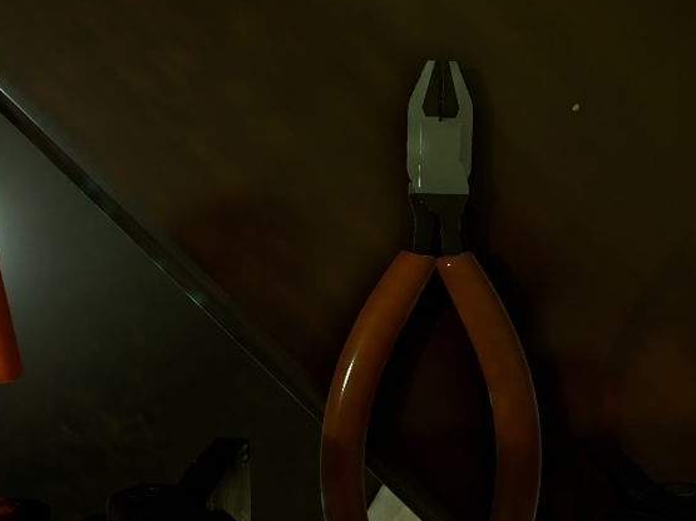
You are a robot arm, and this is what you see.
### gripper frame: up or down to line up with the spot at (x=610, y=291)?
up

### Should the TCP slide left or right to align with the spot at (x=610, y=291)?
right

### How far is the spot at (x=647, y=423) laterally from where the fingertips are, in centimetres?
5.6 centimetres to the right

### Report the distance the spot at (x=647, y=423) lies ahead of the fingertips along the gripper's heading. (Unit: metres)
approximately 0.008 metres

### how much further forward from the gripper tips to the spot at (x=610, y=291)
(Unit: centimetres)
approximately 0.8 centimetres

